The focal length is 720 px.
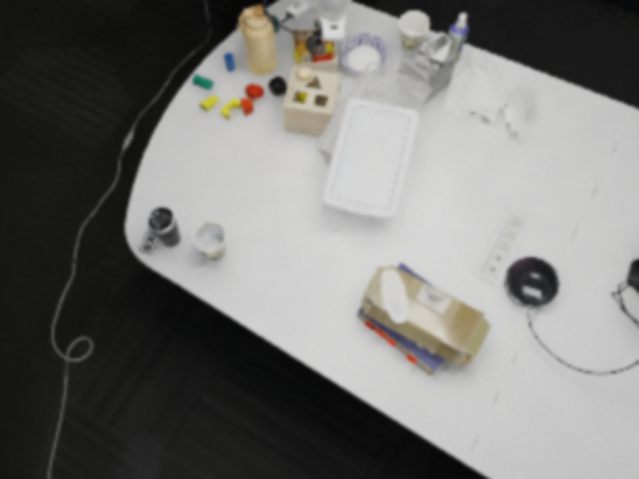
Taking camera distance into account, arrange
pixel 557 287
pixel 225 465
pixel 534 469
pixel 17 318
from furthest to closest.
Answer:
pixel 17 318 → pixel 225 465 → pixel 557 287 → pixel 534 469

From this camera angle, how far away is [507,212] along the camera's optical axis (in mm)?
2056

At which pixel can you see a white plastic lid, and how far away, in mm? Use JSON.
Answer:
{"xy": [376, 144], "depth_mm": 2002}

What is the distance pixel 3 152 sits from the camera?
114.97 inches

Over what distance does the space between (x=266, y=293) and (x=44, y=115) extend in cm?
159.9

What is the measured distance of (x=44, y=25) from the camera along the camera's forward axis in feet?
10.371

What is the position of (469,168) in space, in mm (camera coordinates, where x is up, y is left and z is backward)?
(201, -423, -2109)

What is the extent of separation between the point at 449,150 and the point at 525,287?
1.487 feet

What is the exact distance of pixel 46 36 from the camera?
10.300 feet

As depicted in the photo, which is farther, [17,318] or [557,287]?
[17,318]

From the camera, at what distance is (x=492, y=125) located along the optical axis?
85.09 inches

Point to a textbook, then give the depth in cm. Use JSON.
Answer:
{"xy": [407, 347], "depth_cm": 187.2}

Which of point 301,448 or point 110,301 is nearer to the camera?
point 301,448

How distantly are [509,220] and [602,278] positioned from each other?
277mm

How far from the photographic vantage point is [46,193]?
2.849m

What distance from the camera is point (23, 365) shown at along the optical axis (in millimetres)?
2587

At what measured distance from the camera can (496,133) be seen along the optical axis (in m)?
2.151

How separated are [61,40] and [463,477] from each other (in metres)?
2.433

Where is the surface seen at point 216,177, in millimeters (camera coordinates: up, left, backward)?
(183, 302, -2101)
